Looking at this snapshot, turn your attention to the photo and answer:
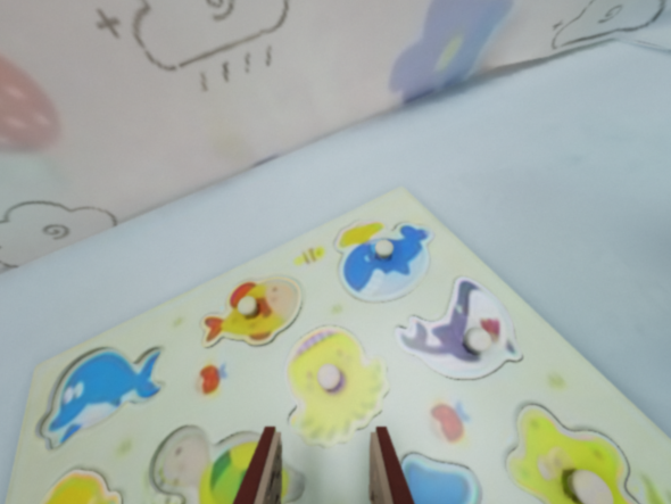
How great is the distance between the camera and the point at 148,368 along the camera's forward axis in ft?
0.55

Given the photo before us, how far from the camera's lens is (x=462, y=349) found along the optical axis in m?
0.14

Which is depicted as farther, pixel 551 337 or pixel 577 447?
pixel 551 337

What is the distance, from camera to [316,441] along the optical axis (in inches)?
5.16

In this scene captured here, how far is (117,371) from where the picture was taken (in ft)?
0.55

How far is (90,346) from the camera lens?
17.7 cm

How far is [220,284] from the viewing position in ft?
0.62

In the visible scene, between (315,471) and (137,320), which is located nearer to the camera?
(315,471)

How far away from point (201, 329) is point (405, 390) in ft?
0.43

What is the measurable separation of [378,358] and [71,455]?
17.7cm

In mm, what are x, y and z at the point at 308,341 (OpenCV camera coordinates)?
(-16, 55, 158)

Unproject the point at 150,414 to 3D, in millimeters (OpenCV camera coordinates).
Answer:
(-106, 93, 148)

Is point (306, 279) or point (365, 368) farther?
point (306, 279)

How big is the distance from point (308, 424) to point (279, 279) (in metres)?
0.09

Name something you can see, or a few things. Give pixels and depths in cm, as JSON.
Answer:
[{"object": "cream ocean puzzle board", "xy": [100, 397], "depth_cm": 16.1}]

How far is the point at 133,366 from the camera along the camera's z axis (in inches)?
6.63

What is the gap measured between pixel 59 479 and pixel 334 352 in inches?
6.23

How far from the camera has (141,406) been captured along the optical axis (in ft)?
0.50
